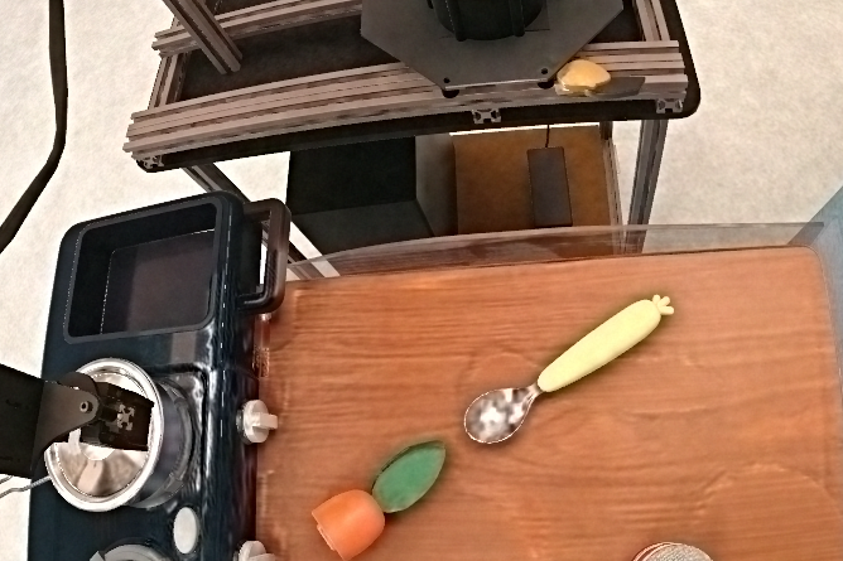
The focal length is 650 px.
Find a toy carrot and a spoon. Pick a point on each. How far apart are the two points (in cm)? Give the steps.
Toy carrot: pixel (352, 533), depth: about 36.2 cm
Spoon: pixel (492, 426), depth: about 38.5 cm
Gap in the image plane: about 10.4 cm
Depth gap = 38.5 - 36.2 = 2.3 cm
Distance = sqrt(gap in the image plane^2 + depth gap^2) = sqrt(10.4^2 + 2.3^2) = 10.7 cm
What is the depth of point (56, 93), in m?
0.20
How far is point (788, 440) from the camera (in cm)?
32.4
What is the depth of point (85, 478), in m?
0.38
